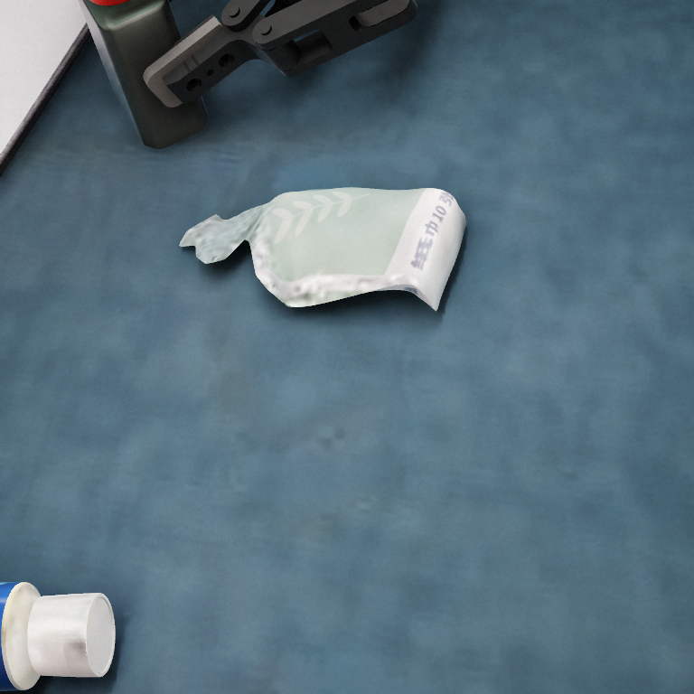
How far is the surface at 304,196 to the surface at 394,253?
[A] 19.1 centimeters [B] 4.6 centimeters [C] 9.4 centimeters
B
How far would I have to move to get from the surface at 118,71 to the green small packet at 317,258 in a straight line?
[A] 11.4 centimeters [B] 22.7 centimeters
A
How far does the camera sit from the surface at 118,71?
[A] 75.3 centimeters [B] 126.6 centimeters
A
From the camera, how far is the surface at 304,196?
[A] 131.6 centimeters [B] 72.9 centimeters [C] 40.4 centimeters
B
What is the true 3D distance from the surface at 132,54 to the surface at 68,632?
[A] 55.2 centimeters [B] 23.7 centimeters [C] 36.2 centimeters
B
